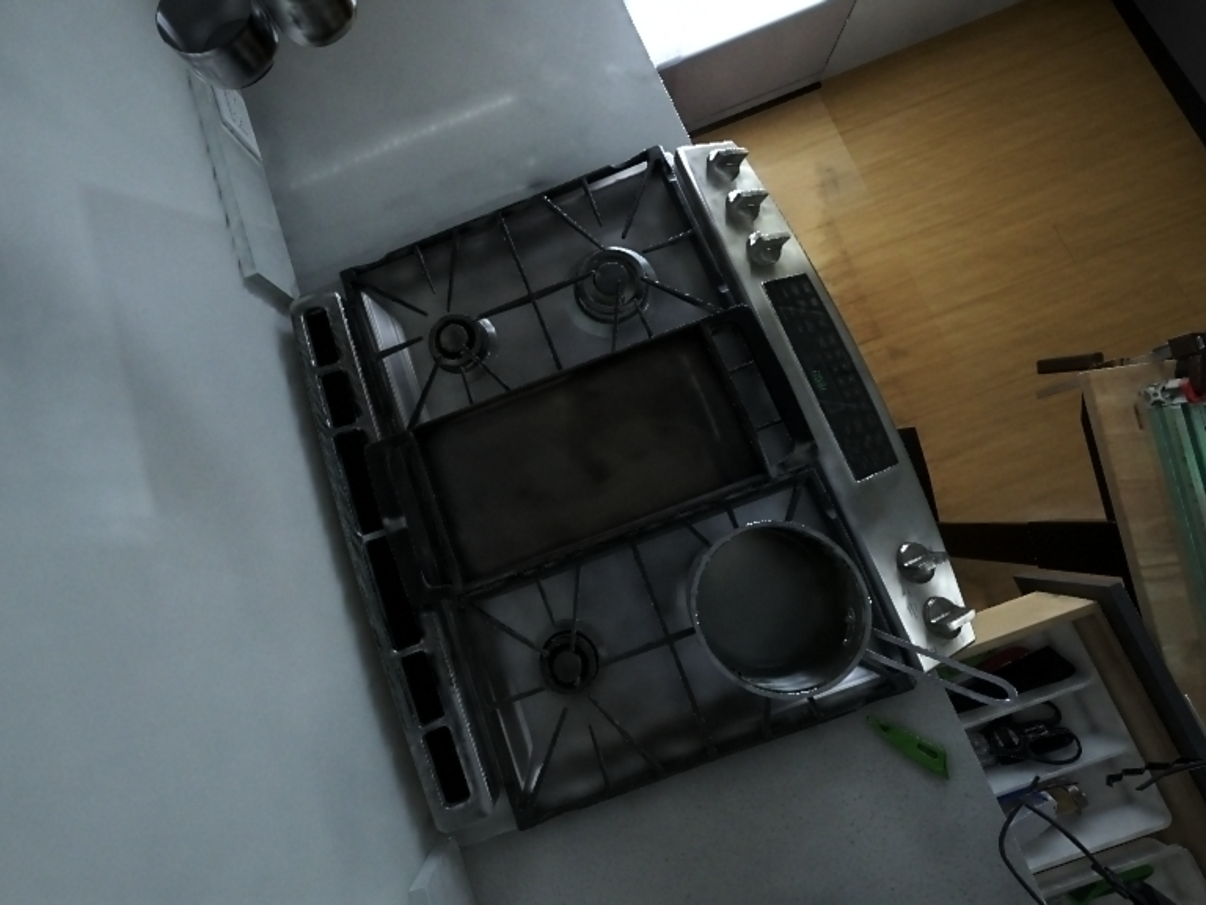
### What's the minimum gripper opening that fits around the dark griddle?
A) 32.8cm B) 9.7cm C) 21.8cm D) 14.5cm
C

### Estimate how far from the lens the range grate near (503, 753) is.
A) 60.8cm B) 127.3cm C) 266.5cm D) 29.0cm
A

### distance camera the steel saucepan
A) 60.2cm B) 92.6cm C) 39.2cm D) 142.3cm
A

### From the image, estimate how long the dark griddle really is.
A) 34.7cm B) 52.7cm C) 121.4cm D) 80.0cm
B

